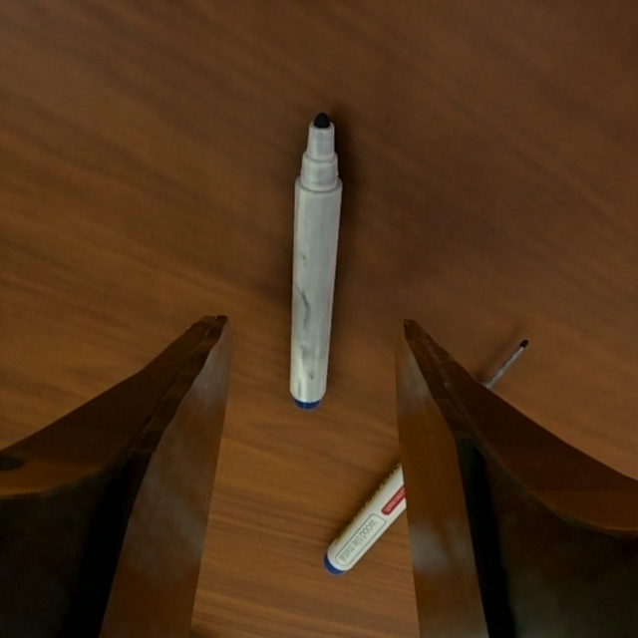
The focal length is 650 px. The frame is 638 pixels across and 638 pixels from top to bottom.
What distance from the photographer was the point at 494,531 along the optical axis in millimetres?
77

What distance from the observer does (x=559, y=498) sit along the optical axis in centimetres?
6.4

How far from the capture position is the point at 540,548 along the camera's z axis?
0.06m

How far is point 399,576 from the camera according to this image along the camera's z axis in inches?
10.50

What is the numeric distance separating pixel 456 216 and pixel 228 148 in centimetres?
5.3

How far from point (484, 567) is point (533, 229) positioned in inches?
3.68

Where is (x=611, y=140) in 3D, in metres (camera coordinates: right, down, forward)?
(0.061, -0.037, 0.135)

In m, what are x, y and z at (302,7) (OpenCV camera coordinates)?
(-0.003, -0.056, 0.116)

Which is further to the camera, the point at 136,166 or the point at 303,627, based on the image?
the point at 303,627

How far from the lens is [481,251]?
154 mm

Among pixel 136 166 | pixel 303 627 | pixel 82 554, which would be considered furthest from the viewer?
pixel 303 627

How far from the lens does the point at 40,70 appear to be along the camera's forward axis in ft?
0.40

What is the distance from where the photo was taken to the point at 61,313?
0.542ft

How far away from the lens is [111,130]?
0.13 metres

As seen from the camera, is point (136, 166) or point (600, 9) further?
point (136, 166)

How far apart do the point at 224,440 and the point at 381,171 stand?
0.10 meters

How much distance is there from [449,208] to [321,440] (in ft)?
0.29

